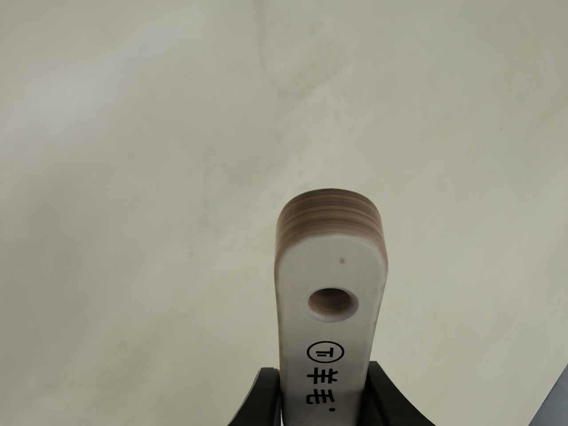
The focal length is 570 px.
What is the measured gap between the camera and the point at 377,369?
0.17 meters

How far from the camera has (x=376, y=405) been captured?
0.15 meters

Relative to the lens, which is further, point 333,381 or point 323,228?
point 333,381

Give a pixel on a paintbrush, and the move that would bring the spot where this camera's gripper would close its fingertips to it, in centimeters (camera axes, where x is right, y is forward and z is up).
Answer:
[344,237], offset (0.2, -6.1, 5.2)

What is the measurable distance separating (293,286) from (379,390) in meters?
0.05

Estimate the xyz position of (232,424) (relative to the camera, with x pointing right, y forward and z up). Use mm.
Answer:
(-12, 138, -51)

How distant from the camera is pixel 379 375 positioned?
0.527ft

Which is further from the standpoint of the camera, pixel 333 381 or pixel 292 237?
pixel 333 381

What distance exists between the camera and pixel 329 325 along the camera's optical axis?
13.5 cm

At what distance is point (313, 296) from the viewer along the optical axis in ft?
0.45

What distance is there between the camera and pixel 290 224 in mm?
121

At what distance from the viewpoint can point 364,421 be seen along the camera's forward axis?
16.1cm

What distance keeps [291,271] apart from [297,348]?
2.8 cm

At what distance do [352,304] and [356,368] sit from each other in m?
0.03

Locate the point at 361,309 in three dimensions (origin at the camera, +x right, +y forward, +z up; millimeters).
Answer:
(18, 131, -22)

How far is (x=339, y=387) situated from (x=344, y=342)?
2.0 cm

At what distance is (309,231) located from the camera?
0.382ft
